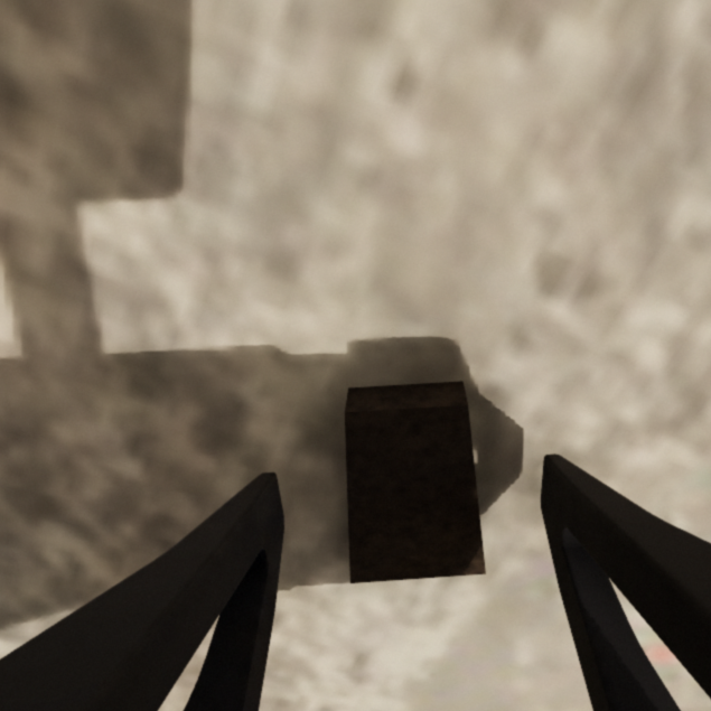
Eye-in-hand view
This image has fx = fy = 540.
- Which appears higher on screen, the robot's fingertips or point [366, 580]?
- The robot's fingertips
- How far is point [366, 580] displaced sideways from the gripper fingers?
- Left 0.012 meters
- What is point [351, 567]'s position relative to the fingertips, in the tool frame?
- Left 0.015 meters / down 0.030 meters / forward 0.007 meters
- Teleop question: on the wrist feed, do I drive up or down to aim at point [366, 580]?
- Down
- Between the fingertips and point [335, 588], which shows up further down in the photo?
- Point [335, 588]
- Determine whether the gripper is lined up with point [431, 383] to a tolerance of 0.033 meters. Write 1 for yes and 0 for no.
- 1
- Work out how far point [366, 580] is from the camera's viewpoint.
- 0.135 meters
